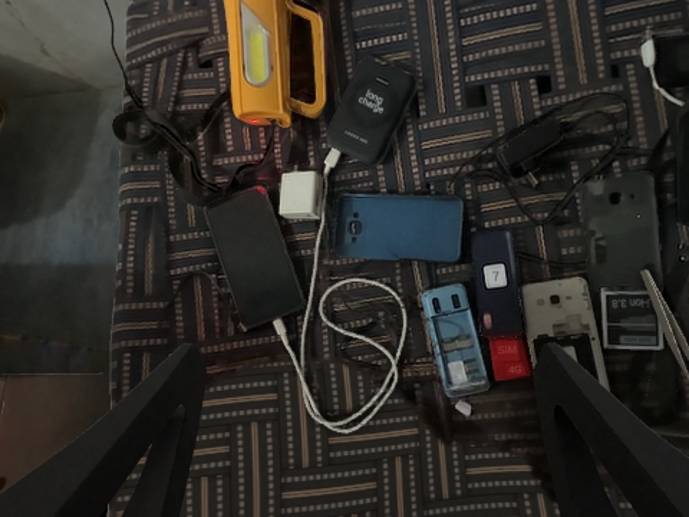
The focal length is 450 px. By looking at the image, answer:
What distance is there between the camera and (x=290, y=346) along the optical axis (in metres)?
0.52

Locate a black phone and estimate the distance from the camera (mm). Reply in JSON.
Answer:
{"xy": [234, 226], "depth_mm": 536}

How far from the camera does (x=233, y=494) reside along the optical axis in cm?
48.3

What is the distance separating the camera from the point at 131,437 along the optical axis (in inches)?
3.51

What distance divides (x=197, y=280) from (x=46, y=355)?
73.8 centimetres

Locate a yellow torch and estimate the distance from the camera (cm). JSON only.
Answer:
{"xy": [247, 40], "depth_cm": 49.6}

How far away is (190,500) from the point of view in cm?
48.1

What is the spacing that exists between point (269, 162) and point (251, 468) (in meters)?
0.35

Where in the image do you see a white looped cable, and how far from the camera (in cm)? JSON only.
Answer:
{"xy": [306, 389], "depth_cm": 50.7}

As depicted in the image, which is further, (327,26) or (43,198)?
(43,198)

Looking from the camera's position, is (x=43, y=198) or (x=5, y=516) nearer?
(x=5, y=516)

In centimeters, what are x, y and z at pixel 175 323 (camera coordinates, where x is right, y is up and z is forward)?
(-19.0, -7.4, 52.5)

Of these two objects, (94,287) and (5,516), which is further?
(94,287)

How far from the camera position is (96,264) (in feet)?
3.50

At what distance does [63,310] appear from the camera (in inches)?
41.88

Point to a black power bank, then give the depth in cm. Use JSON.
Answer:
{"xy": [358, 124], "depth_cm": 51.7}

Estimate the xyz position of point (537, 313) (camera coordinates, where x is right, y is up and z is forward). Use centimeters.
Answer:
(20.9, -6.0, 47.3)

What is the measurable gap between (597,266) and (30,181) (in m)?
1.27

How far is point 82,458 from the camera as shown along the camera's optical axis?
8.0cm

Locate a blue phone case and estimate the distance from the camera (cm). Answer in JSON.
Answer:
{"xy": [358, 230], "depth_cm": 51.9}

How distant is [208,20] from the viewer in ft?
1.90

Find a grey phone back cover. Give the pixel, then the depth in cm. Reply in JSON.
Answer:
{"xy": [626, 247], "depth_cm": 44.9}

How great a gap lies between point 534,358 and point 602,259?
127 mm
